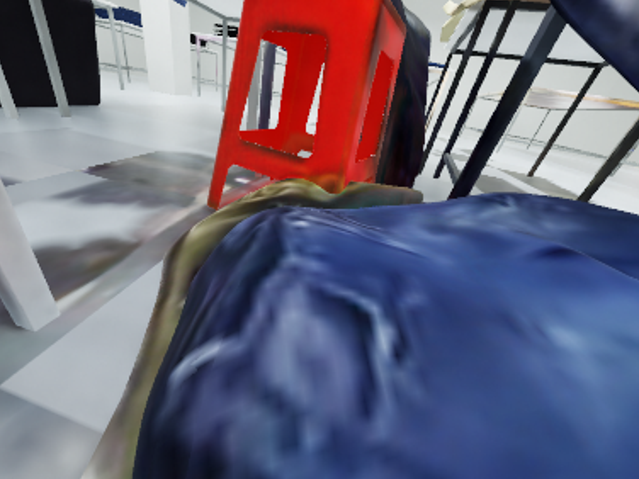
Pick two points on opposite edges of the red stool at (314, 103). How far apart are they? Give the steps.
Actual size ≈ 38.5 cm
Opposite edges: (227, 88), (387, 116)
Size in the image = sqrt((387 - 227)^2 + (116 - 88)^2) = 162 px
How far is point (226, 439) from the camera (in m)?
0.152
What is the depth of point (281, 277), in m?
0.201
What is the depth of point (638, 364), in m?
0.190
